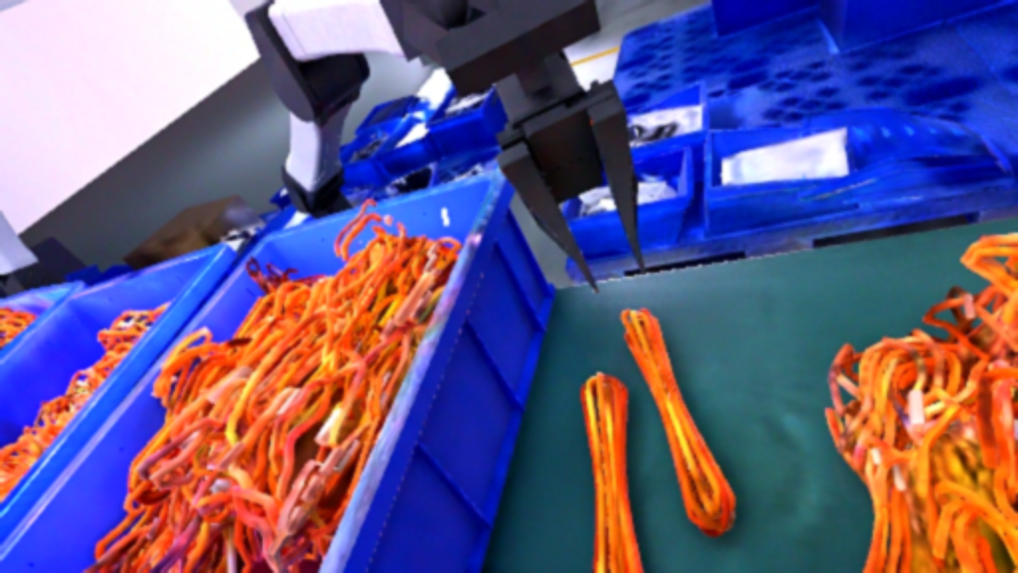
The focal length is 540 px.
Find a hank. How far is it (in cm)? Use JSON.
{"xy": [299, 528], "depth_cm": 26.8}
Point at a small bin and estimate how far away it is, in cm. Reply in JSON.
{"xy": [754, 191], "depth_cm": 130.6}
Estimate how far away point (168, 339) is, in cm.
55.7
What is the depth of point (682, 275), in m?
0.510
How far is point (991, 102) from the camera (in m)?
1.345
